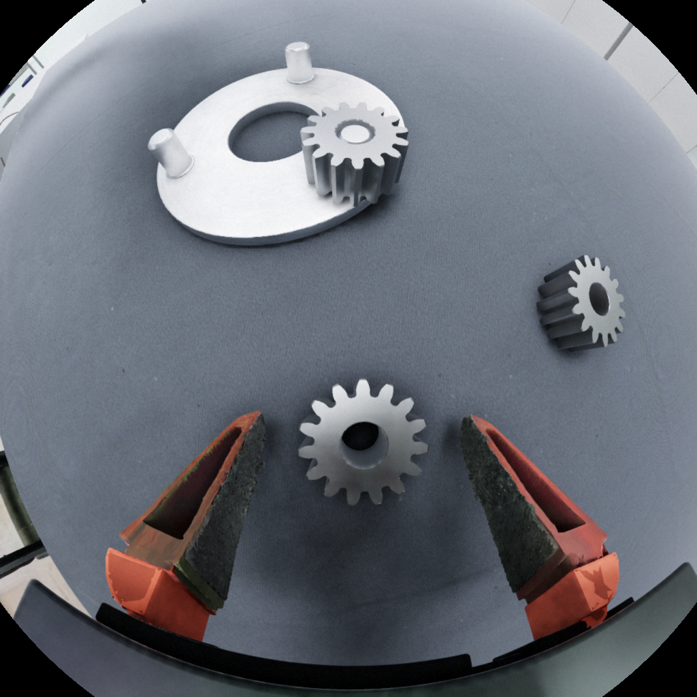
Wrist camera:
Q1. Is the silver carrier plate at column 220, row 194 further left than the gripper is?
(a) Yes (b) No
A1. a

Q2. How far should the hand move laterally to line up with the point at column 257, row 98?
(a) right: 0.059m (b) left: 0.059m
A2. b

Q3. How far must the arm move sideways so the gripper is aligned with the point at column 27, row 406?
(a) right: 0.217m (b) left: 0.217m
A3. b

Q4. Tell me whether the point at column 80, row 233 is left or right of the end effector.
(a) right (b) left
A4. b

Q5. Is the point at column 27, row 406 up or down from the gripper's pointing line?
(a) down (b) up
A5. a

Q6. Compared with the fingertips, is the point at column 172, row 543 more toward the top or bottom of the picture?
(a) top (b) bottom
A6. b

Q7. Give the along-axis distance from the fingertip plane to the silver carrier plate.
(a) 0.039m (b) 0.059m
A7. b

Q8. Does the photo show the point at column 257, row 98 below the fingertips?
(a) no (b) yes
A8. a

